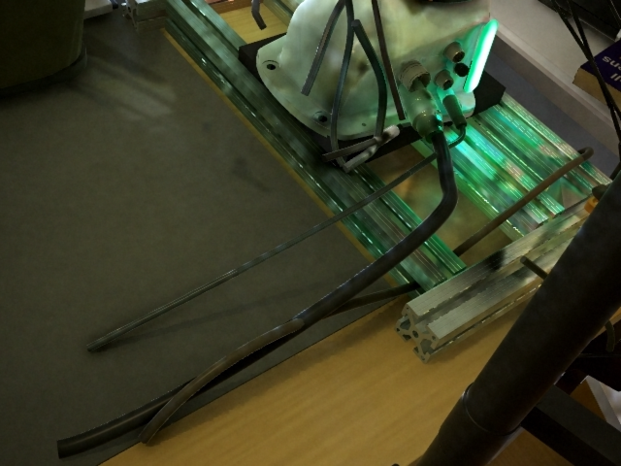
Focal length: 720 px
Guess how far the spot at (510, 264) is from the lens. Round it. Reply in plain English.
Answer:
About 60 cm from the camera.
Looking at this photo, what's the depth of the spot at (517, 322)? Round it. Reply in plain English.
Answer:
About 29 cm.
i need the depth for the spot at (506, 347)
Round it. Reply in plain English.
Answer:
Depth: 30 cm.
Measured from the camera, is the spot at (477, 446) farther than the spot at (317, 183)? Yes or no?
Answer:
no
How much distance separates the camera from the spot at (93, 136)? Round it. Reply in plain English.
Answer:
Around 65 cm.
How far back from the lens is the spot at (433, 207)? Round it. Reply in plain English.
Answer:
Estimated at 67 cm.
Work out how far the spot at (510, 264) is from the spot at (93, 136). Round it. Reply in plain English.
Answer:
Close to 38 cm.
